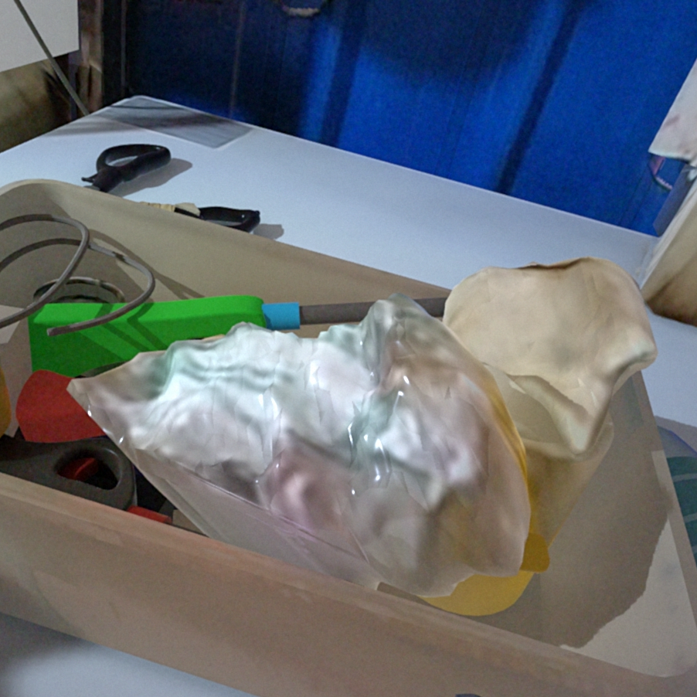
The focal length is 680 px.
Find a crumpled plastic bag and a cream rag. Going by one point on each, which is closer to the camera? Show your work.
Crumpled plastic bag: pixel (201, 420), depth ≈ 18.8 cm
Cream rag: pixel (549, 327), depth ≈ 24.8 cm
Compare the depths: 18.8 < 24.8
Answer: crumpled plastic bag
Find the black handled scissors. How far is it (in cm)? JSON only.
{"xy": [162, 158], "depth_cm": 59.3}
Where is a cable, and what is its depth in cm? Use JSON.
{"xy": [107, 319], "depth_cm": 28.4}
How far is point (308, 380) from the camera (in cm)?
19.0
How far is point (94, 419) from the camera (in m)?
0.195
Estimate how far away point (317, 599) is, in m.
0.176
